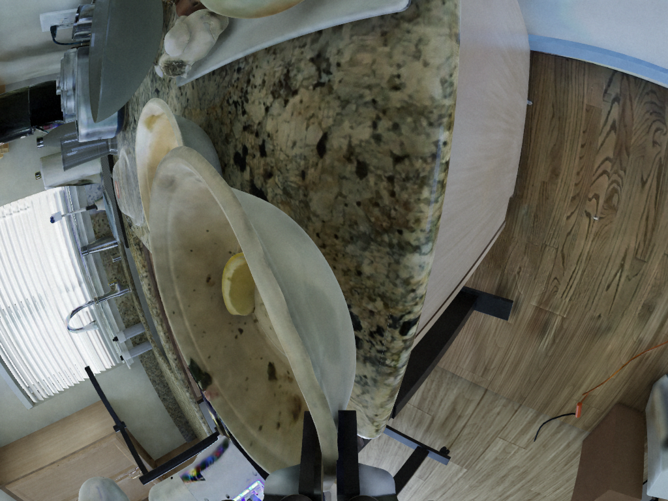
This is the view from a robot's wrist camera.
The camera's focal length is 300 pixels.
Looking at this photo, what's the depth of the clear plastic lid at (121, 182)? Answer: Around 57.6 cm
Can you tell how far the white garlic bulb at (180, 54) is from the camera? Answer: Around 19.9 cm
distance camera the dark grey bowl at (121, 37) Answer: Around 22.3 cm
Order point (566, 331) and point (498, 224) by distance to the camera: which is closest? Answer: Point (498, 224)
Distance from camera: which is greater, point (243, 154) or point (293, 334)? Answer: Point (243, 154)
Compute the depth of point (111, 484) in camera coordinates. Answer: Around 34.2 cm
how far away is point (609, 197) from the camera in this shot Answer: Around 64.2 cm
